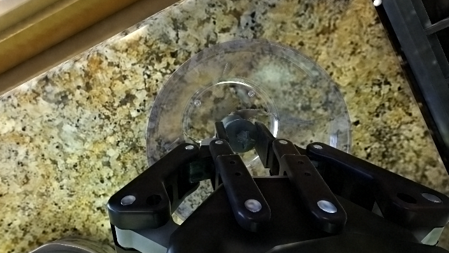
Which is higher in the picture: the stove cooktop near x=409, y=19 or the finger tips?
The stove cooktop near x=409, y=19.
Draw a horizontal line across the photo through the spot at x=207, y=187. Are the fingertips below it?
No.
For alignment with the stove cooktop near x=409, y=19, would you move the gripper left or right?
Right.
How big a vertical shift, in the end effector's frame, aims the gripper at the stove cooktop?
Up: 9.6 centimeters.
